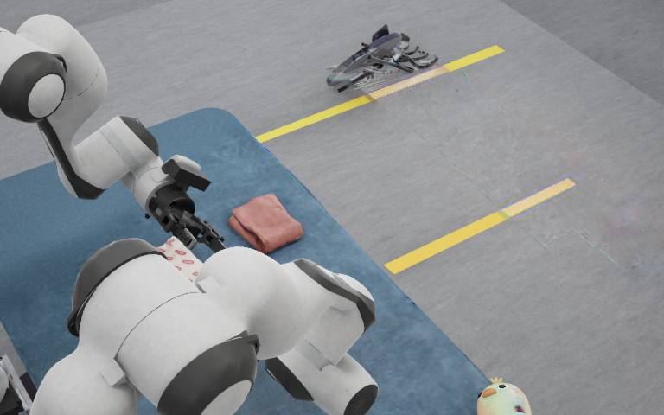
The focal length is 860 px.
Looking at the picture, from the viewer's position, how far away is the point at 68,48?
130.0cm

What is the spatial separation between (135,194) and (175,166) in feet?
0.365

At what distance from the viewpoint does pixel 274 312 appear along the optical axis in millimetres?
921

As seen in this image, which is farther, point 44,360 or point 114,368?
point 44,360

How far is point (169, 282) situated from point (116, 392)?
0.387 ft

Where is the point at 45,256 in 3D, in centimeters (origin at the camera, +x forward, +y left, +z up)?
(178.4, 59.3, -10.1)

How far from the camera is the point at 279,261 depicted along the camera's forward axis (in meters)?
1.821

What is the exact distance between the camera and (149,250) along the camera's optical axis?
34.84 inches

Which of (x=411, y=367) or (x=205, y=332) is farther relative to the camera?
(x=411, y=367)

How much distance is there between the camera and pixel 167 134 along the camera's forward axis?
210.0 cm

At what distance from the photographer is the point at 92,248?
5.936 ft

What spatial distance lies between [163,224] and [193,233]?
2.93 inches

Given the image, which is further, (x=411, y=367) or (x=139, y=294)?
(x=411, y=367)

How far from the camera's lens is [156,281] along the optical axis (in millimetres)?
852

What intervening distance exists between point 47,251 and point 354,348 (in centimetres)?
67.3

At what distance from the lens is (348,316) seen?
1.201m

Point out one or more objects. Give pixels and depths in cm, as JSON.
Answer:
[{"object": "folded cloth", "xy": [250, 218], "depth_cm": 188.4}]

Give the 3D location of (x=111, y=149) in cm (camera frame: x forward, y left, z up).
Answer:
(157.5, 40.2, 10.7)
